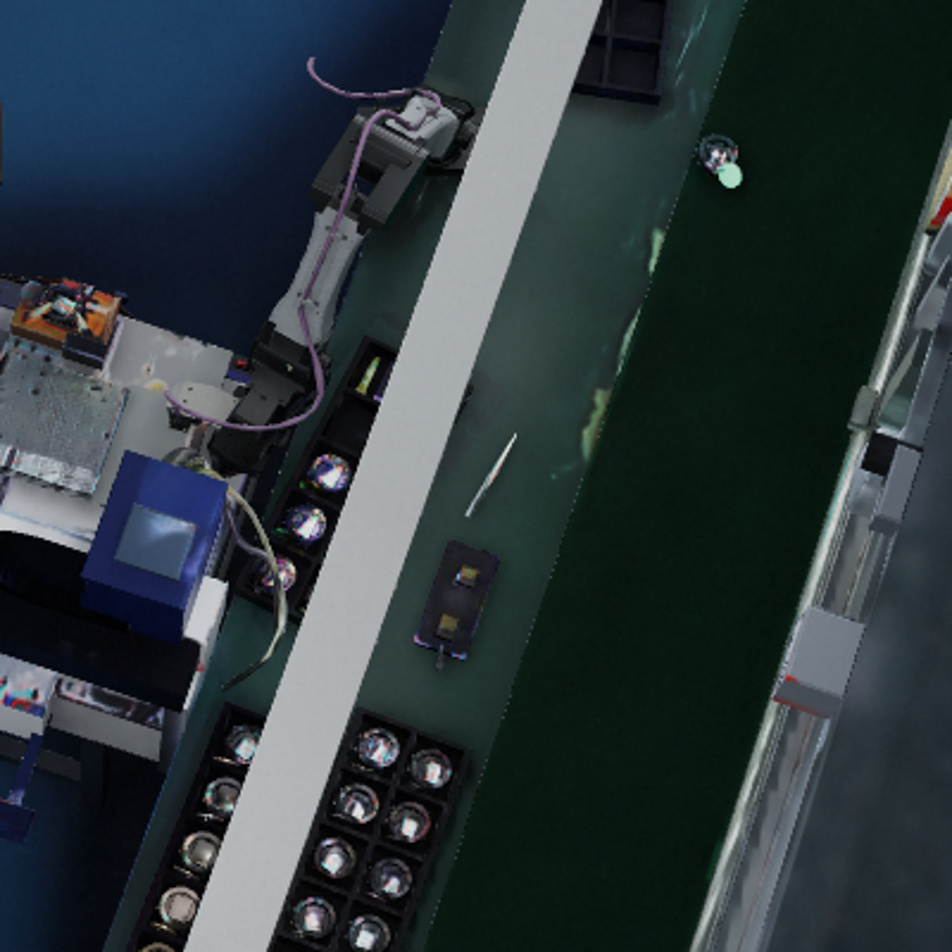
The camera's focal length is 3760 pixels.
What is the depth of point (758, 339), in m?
4.460
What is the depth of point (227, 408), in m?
4.345
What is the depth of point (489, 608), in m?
4.341
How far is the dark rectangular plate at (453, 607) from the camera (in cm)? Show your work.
Actual size ~ 13.5 cm
Edges: (438, 654), (475, 547)
Size in pixels = sqrt((475 - 438)**2 + (654 - 547)**2) = 113 px
Depth = focal length * actual size / size in pixels = 3760 * 13.5 / 113 = 449.2 cm
